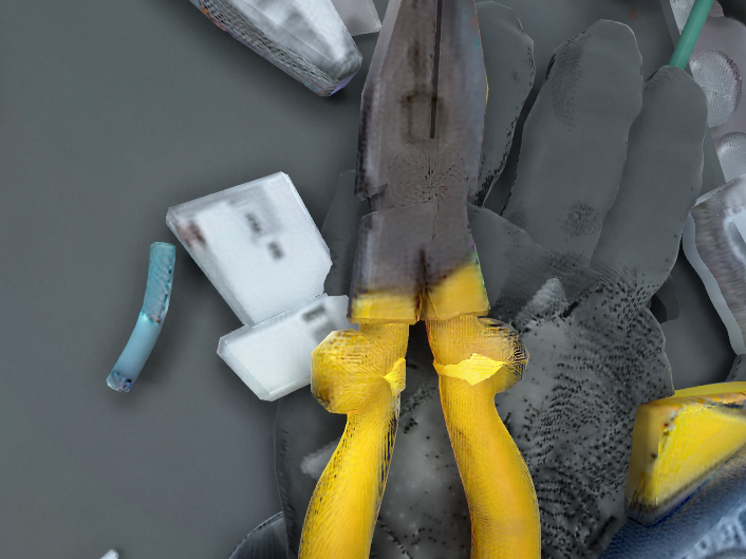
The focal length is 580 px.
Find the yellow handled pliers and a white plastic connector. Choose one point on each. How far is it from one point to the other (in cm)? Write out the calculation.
Yellow handled pliers: pixel (410, 106), depth ≈ 12.4 cm
White plastic connector: pixel (231, 230), depth ≈ 13.5 cm
Gap across the image ≈ 4.7 cm
Depth gap = 13.5 - 12.4 = 1.1 cm
Total distance = √(gap across the image² + depth gap²) = √(4.7² + 1.1²) = 4.8 cm
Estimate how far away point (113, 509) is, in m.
0.148
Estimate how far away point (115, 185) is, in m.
0.142
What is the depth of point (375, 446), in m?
0.121
